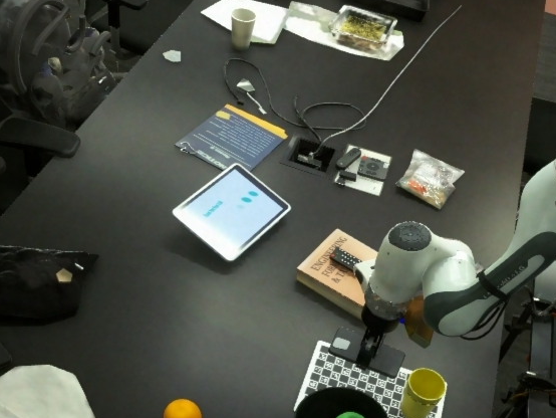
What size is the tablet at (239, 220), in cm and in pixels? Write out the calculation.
Real size: about 19.5 cm
Edge pixels: (207, 184), (257, 240)
Size in pixels = sqrt((257 - 207)^2 + (240 - 184)^2) = 75 px
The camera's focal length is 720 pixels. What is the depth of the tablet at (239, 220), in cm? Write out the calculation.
Depth = focal length * real size / size in pixels = 720 * 19.5 / 75 = 187.2 cm
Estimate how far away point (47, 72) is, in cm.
196.1
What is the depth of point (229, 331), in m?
1.596
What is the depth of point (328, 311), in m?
1.679
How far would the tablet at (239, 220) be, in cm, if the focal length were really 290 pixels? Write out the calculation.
Depth = focal length * real size / size in pixels = 290 * 19.5 / 75 = 75.4 cm
